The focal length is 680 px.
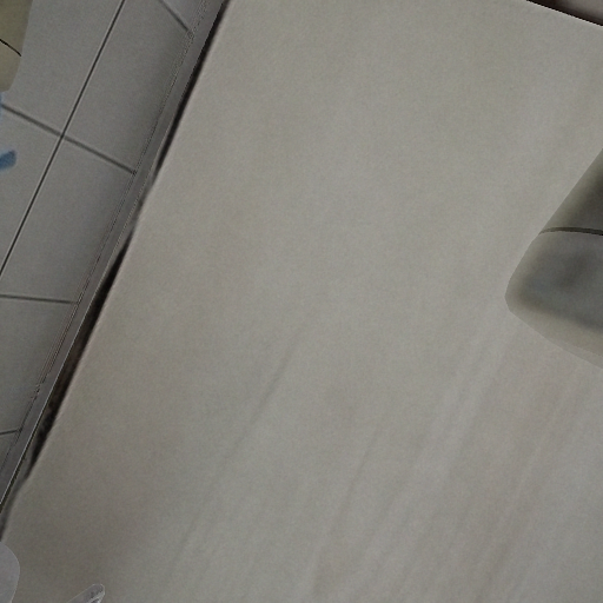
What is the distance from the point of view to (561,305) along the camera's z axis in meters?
0.075

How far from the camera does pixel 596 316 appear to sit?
7.0 cm

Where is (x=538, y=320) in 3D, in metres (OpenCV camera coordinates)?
(0.029, 0.002, 0.083)

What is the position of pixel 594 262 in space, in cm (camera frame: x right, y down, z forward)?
(3.1, -0.4, 7.3)

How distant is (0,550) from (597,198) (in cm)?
36.1

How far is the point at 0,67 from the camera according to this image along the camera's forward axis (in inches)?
6.55

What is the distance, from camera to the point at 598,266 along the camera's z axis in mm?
72

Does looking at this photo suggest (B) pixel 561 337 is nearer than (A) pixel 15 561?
Yes

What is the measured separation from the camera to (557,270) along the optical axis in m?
0.077

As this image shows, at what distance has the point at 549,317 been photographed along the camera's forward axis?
77 millimetres

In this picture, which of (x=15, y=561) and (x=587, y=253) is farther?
(x=15, y=561)

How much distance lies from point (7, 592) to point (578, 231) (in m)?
0.341

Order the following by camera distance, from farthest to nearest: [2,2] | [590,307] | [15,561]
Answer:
1. [15,561]
2. [2,2]
3. [590,307]

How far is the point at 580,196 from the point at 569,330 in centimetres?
1.8

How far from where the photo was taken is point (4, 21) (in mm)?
162

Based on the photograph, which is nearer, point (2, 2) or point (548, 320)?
point (548, 320)

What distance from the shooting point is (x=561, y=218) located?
8.4 cm

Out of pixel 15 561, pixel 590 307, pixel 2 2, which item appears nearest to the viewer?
pixel 590 307

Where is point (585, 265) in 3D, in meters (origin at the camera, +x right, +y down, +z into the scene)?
(0.031, -0.004, 0.073)

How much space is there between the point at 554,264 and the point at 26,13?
0.153m

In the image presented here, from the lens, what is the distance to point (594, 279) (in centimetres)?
7.2
